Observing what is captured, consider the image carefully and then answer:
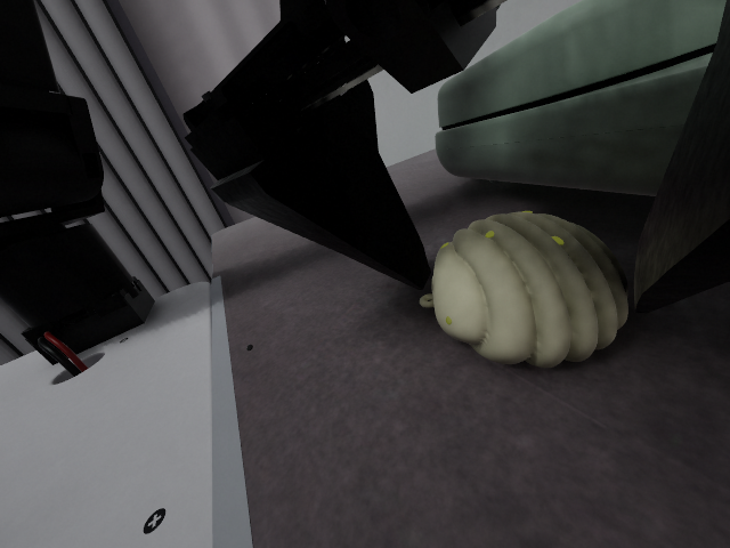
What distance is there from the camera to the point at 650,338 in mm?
70

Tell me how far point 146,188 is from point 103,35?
0.436 meters

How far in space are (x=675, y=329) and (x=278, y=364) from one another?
0.123 metres

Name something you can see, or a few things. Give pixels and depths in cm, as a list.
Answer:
- cream bun (545,270): 6.6 cm

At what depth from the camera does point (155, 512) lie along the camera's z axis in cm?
6.9

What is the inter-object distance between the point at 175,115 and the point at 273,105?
4.282 feet

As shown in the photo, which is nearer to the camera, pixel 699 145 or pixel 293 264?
pixel 699 145

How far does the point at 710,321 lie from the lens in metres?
0.070

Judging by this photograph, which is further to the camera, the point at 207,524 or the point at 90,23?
the point at 90,23

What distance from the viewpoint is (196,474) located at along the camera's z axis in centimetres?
7.5

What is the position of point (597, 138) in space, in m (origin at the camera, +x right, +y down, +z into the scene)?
(0.091, -0.053, 0.105)

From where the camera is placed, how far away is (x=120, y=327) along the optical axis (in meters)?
0.191

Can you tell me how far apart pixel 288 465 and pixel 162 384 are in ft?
0.286

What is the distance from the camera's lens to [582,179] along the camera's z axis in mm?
124

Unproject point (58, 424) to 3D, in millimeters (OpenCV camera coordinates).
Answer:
(-133, 65, 116)

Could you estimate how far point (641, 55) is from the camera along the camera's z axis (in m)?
0.108

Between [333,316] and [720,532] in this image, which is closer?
[720,532]

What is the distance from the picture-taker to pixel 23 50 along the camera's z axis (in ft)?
0.465
